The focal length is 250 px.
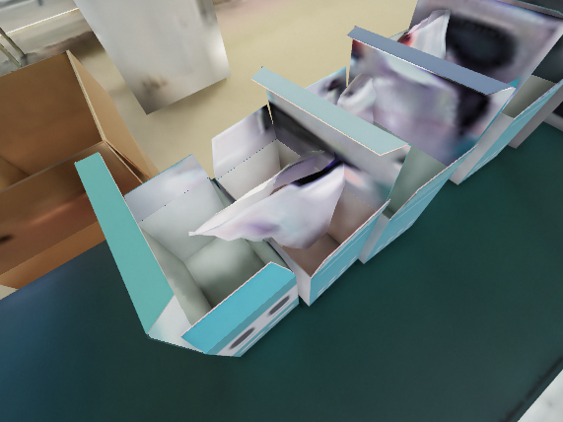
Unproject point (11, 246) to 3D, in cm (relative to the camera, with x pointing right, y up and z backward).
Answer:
(-60.3, -7.9, -51.4)

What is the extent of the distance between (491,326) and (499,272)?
0.06 metres

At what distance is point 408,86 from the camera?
0.22 meters

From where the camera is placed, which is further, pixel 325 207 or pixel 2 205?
pixel 2 205

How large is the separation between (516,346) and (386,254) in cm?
14.0

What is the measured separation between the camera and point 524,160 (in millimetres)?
373

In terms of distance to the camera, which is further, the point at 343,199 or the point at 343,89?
the point at 343,89

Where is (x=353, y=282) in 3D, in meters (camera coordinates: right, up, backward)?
(0.084, -0.085, -0.302)

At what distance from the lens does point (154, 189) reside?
0.21m

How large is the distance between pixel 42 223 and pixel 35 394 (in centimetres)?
40.8

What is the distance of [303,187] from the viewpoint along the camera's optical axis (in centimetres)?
19.8

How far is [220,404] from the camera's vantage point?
0.820 feet

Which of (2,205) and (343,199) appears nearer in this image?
(343,199)

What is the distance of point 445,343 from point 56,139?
49.89 inches

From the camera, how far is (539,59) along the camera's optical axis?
222mm

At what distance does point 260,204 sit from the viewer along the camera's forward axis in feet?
0.62

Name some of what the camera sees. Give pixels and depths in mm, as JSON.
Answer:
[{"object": "open box", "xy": [402, 80], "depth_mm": 221}]

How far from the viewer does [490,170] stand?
36.9 cm
